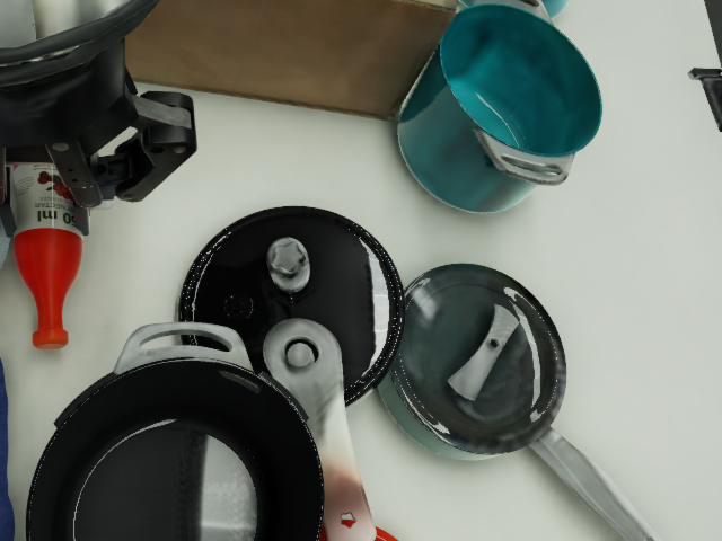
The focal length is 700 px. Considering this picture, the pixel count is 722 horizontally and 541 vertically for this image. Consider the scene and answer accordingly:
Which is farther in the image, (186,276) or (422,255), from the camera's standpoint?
(422,255)

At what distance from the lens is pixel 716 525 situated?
17.06 inches

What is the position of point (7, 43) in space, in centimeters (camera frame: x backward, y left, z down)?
(-18.0, 9.1, -5.9)

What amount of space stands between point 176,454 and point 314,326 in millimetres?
95

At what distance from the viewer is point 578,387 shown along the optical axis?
44.2 centimetres

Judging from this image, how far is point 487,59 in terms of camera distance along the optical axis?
481 mm

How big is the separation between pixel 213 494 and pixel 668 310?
1.092ft

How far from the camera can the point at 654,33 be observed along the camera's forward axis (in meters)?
0.607

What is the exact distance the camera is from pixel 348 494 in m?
0.331

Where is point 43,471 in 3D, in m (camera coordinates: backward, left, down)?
(-0.263, 0.120, 0.076)

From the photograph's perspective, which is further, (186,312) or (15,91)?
(186,312)

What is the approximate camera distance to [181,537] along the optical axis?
338 mm

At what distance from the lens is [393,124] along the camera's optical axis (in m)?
0.479

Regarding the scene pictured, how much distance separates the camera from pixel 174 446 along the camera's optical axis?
1.158 ft

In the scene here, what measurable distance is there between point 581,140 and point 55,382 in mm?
333

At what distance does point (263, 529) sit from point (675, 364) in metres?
0.297

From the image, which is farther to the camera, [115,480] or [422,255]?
[422,255]
